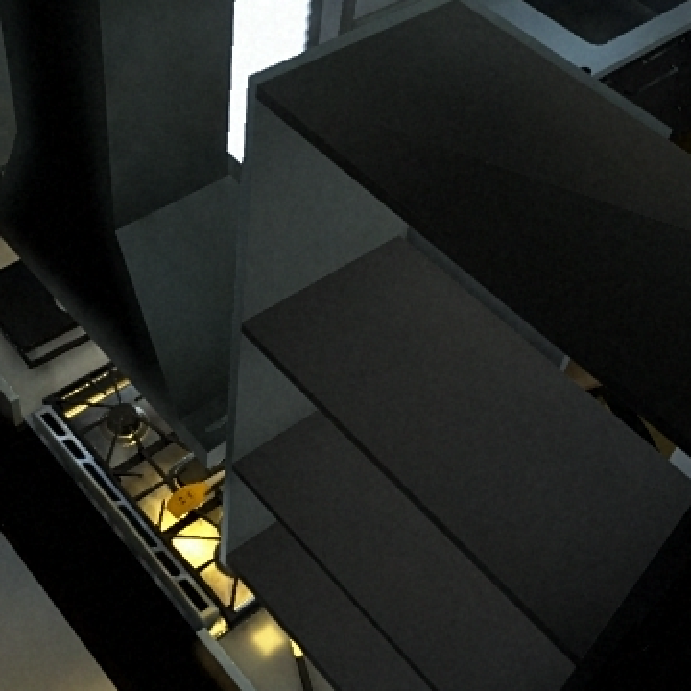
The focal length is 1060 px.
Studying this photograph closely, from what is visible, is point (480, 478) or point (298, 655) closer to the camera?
point (480, 478)

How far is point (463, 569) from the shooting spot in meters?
1.586

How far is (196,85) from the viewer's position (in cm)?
149.1

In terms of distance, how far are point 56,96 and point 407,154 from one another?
0.676 meters

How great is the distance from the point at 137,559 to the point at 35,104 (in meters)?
1.223

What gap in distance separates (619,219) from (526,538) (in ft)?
1.330

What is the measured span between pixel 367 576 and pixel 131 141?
71.5cm

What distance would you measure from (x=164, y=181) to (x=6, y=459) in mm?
1618

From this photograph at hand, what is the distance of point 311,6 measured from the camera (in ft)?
11.674

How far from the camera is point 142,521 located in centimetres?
246.2

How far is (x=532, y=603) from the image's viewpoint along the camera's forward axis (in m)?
1.185

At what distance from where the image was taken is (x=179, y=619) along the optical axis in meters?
2.411

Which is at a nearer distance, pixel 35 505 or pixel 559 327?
pixel 559 327

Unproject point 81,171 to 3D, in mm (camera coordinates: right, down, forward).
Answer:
(-395, -260, 1563)

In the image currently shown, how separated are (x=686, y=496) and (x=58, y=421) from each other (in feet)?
5.648

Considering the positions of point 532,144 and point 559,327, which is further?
point 532,144

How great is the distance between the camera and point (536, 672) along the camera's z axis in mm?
1497

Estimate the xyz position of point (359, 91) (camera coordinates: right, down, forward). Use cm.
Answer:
(1.5, -26.8, 111.4)

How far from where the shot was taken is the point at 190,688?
2.630m

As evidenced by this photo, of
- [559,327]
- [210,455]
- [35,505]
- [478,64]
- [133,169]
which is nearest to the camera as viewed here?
[559,327]

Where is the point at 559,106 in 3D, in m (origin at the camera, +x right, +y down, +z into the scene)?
(0.227, -0.254, 1.135)

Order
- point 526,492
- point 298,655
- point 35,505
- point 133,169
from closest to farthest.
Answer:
point 526,492
point 133,169
point 298,655
point 35,505

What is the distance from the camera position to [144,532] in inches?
95.80
